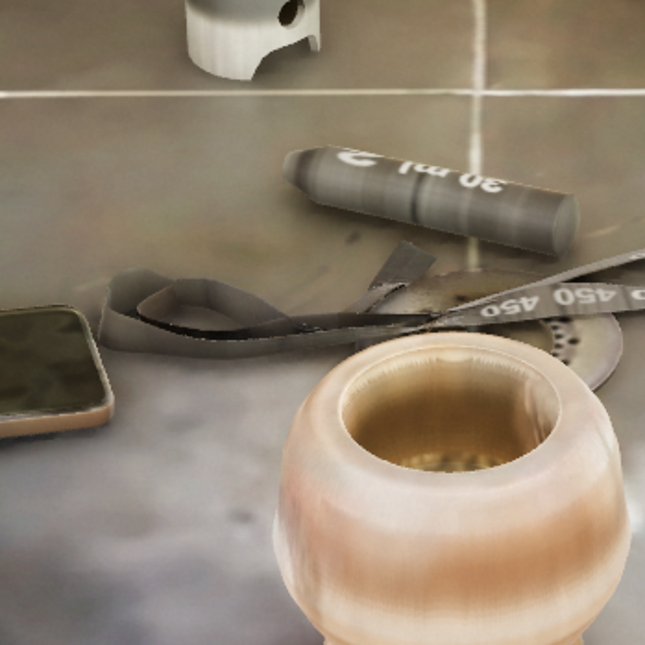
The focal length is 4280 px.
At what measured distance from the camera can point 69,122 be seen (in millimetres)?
1765

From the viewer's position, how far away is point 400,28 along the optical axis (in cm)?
182.1

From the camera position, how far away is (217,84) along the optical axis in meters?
1.79

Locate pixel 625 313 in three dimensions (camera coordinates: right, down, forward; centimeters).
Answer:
(11.6, -0.4, 163.6)

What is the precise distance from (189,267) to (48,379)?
0.10 metres

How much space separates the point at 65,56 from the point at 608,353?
32.1 cm

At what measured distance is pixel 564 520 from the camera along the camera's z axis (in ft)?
4.49

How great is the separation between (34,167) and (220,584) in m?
0.29

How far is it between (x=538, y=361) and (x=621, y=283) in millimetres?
244

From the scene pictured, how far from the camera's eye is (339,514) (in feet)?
4.49

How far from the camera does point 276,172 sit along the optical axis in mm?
1728

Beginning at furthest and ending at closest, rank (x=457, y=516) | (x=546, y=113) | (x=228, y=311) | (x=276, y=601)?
(x=546, y=113)
(x=228, y=311)
(x=276, y=601)
(x=457, y=516)

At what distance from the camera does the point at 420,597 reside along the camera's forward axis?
1367mm

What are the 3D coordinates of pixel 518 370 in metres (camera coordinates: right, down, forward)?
(0.065, 0.016, 1.420)

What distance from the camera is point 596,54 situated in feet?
5.90

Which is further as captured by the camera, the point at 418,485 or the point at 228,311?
the point at 228,311

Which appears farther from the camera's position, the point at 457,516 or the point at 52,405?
the point at 52,405
